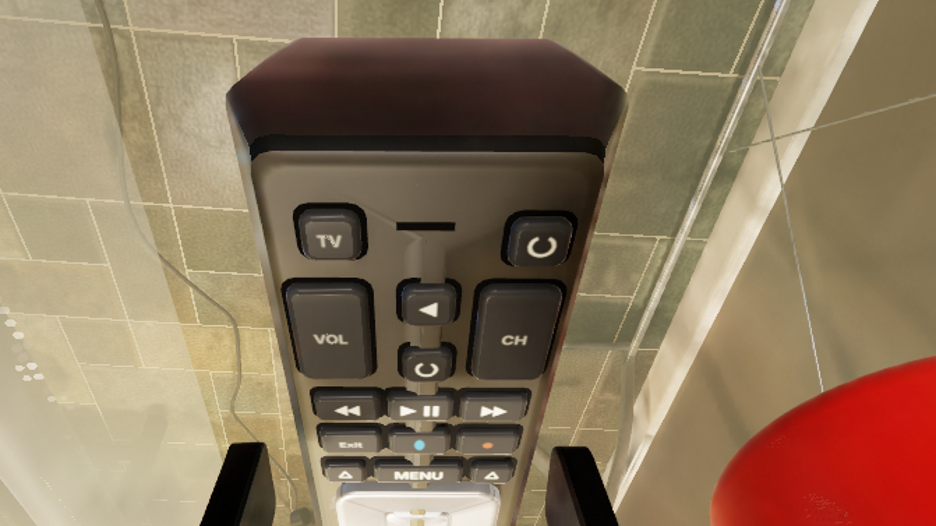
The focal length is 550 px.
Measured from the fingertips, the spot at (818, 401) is 9 centimeters away.
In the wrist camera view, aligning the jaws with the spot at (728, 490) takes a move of 8 centimeters to the right and 2 centimeters down.
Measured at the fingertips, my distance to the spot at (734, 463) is 8 centimeters.
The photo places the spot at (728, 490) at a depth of 14 centimeters.
